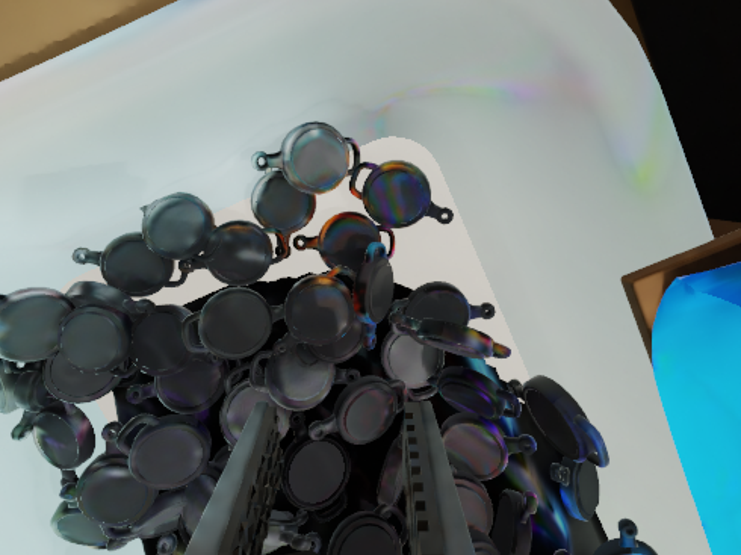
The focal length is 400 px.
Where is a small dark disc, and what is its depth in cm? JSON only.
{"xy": [380, 294], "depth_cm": 15.3}
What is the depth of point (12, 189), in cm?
10.6
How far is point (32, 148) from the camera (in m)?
0.093
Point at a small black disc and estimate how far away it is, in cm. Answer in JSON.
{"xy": [102, 319], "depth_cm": 14.4}
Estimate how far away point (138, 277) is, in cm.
15.7
